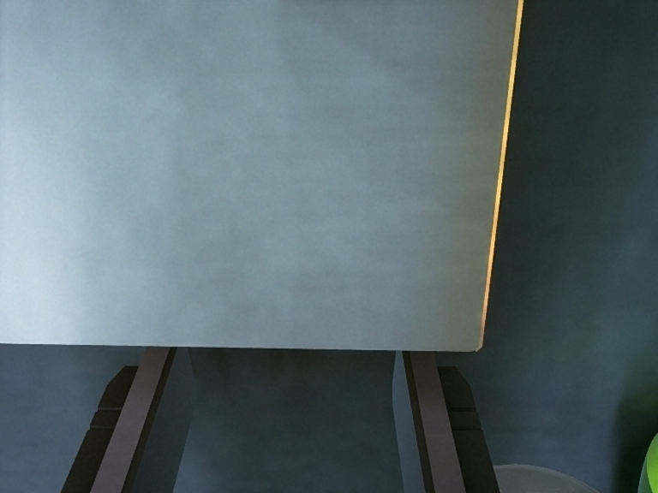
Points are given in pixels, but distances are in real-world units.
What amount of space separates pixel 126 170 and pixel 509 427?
0.130 meters

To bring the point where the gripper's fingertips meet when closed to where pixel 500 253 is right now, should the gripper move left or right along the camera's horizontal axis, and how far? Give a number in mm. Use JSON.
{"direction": "right", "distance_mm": 51}

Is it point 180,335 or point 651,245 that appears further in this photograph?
point 651,245

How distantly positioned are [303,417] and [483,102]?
109mm

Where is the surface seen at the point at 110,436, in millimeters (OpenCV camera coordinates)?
(-41, 36, 97)

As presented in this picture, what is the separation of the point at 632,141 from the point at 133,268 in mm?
111

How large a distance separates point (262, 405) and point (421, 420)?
6.6 cm

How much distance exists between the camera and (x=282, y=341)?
0.289 ft

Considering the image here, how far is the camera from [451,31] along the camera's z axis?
0.069m

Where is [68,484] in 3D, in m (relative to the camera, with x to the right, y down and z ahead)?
(-0.045, 0.041, 0.089)

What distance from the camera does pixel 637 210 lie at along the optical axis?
12.5 cm

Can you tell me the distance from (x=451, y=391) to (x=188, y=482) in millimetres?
98

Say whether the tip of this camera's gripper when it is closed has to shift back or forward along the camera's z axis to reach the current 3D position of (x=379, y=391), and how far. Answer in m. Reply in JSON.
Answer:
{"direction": "forward", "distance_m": 0.031}

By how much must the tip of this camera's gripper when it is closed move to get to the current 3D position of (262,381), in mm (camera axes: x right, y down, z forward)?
(-10, 8, 29)

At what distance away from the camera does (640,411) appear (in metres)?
0.150

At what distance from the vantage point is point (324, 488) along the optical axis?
161mm

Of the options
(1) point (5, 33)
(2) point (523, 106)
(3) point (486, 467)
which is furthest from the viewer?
(2) point (523, 106)

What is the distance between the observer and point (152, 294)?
0.084 metres

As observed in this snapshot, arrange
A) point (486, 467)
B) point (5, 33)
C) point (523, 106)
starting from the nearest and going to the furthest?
1. point (5, 33)
2. point (486, 467)
3. point (523, 106)

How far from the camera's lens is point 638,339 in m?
0.140

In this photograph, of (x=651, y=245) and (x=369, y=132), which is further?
(x=651, y=245)

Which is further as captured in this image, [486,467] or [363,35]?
[486,467]

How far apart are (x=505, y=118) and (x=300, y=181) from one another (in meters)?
0.031

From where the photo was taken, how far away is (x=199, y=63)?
0.070 m

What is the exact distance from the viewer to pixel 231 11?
0.221 feet

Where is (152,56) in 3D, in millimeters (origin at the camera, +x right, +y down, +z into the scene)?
(-24, -26, 70)

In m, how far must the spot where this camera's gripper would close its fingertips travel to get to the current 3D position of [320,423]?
0.042
